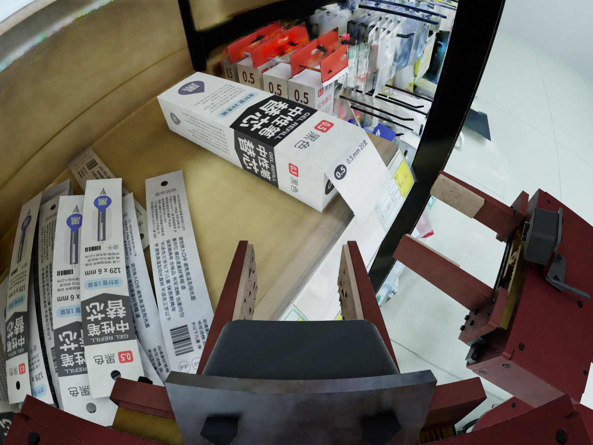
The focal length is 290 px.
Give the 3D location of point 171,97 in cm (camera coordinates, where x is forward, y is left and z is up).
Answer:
(24.3, 12.0, 12.0)

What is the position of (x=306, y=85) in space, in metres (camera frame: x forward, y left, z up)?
(0.325, -0.013, 0.165)

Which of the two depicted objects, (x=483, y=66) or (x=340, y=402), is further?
(x=483, y=66)

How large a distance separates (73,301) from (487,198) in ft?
0.96

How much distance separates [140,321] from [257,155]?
0.470 ft

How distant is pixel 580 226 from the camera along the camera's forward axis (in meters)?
0.15

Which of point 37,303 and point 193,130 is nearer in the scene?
point 37,303

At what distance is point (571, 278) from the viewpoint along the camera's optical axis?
0.13 m

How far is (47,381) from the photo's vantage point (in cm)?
11.6

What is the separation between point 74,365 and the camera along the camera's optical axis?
0.12m

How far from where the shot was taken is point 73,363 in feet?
0.40

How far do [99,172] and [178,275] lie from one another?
0.17 metres

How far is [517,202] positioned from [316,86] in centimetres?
25.3

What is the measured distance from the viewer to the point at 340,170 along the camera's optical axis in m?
0.19

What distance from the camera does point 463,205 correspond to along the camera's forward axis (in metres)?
0.19

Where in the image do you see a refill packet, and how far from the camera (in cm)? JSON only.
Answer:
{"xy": [15, 308], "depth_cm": 13.9}

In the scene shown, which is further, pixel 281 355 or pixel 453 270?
pixel 453 270

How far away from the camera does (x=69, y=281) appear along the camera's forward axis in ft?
0.51

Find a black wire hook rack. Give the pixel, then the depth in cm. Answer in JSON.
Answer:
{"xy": [413, 109], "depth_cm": 58.7}
